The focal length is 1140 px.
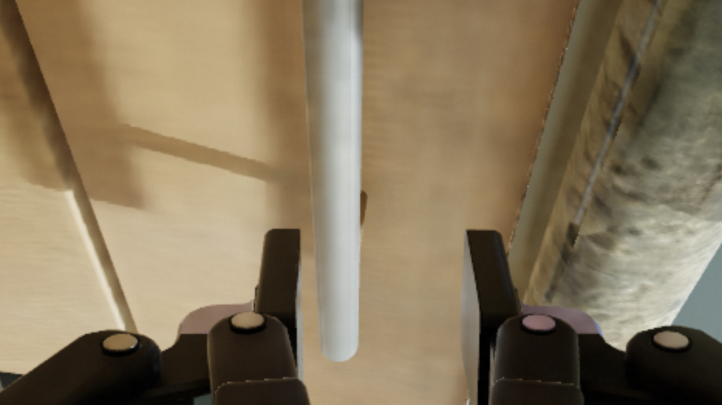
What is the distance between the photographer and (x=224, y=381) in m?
0.154

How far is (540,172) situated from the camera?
0.296 m

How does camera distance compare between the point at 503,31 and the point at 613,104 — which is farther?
the point at 503,31

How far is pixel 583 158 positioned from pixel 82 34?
111 millimetres

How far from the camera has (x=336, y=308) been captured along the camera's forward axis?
0.921ft

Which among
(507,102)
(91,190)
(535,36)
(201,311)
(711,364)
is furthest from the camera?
(91,190)

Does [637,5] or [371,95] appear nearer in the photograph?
[637,5]

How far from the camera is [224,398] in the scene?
143 millimetres

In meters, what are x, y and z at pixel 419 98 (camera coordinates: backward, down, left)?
(-0.254, -0.023, -0.013)

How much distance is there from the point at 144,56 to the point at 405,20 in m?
0.062

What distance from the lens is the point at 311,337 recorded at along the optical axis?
376 millimetres

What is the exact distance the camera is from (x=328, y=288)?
10.71 inches

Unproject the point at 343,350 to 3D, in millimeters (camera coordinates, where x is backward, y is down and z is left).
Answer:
(-304, 39, 5)

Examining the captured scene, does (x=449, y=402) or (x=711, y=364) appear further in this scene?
(x=449, y=402)

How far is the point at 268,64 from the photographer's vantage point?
0.250 metres

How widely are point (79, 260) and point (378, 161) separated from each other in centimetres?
11.8

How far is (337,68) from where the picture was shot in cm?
19.7

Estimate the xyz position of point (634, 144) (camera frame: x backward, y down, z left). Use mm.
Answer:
(-211, -11, -50)

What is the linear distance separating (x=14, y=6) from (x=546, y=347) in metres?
0.155

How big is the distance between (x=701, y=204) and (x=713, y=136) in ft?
0.077

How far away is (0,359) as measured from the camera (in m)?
0.432

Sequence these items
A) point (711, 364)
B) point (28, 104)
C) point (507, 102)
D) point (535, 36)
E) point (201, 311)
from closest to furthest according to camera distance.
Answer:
point (711, 364), point (201, 311), point (535, 36), point (507, 102), point (28, 104)

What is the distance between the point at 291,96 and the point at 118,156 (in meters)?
0.058
